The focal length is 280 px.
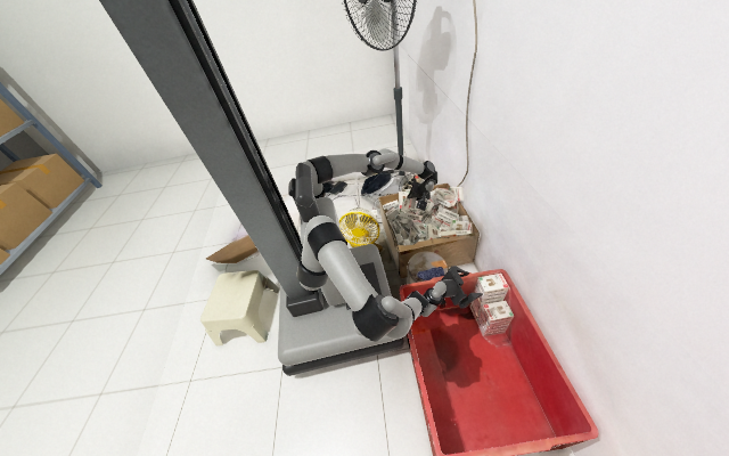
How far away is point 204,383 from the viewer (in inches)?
46.98

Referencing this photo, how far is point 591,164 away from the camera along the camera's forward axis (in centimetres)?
61.7

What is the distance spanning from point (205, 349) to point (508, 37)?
65.59 inches

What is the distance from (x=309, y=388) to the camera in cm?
112.2

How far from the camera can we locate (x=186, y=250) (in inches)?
70.62

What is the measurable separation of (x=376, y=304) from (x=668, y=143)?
573 millimetres

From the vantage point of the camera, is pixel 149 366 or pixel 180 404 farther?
pixel 149 366

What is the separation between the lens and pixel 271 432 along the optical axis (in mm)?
1035

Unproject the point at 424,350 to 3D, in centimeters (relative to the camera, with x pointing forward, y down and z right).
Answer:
(114.7, 49.6, 24.2)

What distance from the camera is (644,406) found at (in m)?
0.601

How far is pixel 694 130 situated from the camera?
0.423 m

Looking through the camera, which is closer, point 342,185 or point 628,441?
point 628,441

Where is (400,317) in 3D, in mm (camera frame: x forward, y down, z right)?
(642, 203, 81)

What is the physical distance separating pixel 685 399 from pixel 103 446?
1.761m

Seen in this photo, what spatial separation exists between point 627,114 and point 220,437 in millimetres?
1508

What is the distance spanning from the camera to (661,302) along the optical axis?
524mm

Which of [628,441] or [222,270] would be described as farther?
[222,270]
